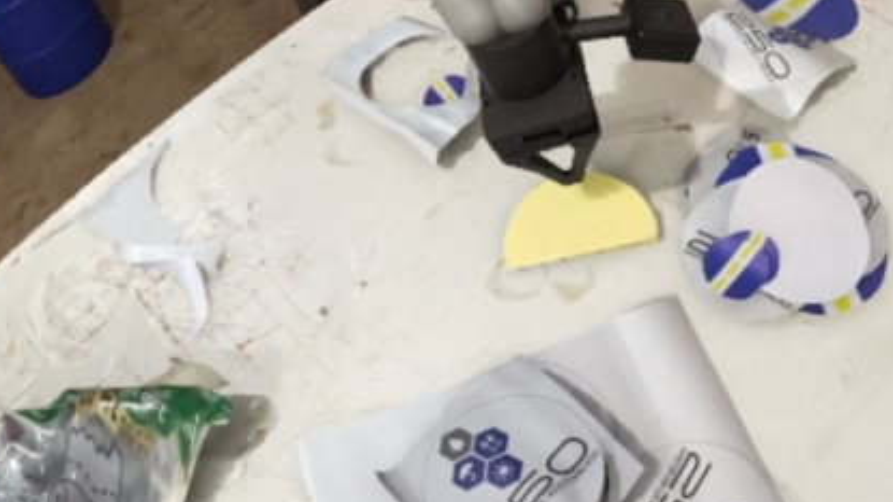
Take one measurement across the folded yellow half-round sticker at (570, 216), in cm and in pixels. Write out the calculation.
Actual size ≈ 11.1 cm
Opposite edges: (505, 228), (647, 203)
Size in the image = √((647 − 505)² + (228 − 203)²) = 144 px
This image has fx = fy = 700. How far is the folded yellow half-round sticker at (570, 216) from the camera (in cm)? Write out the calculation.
Depth = focal length × actual size ÷ size in the image = 700 × 11.1 ÷ 144 = 54.0 cm
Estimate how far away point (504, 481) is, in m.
0.403
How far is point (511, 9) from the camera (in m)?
0.376
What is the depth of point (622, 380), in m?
0.463
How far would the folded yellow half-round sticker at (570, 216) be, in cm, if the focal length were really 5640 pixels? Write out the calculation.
Depth = focal length × actual size ÷ size in the image = 5640 × 11.1 ÷ 144 = 434.8 cm
